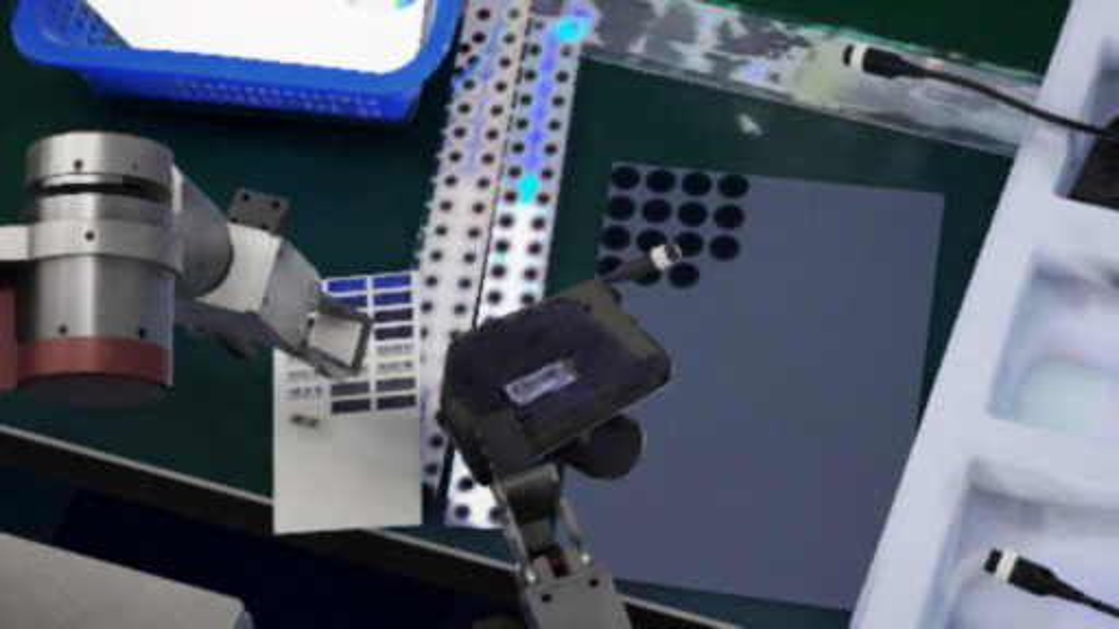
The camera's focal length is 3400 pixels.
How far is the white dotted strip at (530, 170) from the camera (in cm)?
193.5
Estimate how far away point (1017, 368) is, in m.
1.817
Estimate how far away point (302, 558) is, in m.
2.215
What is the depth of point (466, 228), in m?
1.913
